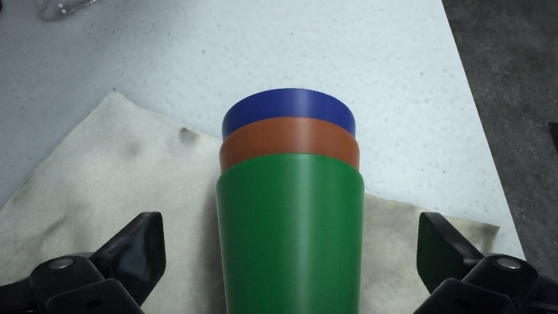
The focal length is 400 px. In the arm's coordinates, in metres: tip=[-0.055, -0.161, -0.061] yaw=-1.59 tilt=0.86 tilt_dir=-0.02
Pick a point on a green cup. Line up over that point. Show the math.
Green cup: at (279, 279)
Where the gripper would land: (291, 246)
Offset right in the picture ~ -0.004 m
Offset up in the picture ~ -0.012 m
Picture right, in the arm's axes = (cos(yaw), sin(yaw)) = (cos(-1.59), sin(-1.59)) = (-0.019, -1.000)
Picture up, in the arm's axes = (-sin(yaw), cos(yaw)) = (1.000, -0.019)
Move = offset right * picture right + offset up * picture up = -0.004 * (-0.019, -1.000) + (-0.012) * (1.000, -0.019) = (-0.012, 0.004) m
Goal = tip + move = (-0.055, -0.161) + (-0.012, 0.004) = (-0.067, -0.157) m
Length of the move = sqrt((-0.012)**2 + 0.004**2) = 0.013 m
Lined up to begin with (within 0.02 m)? 0.013 < 0.02, so yes
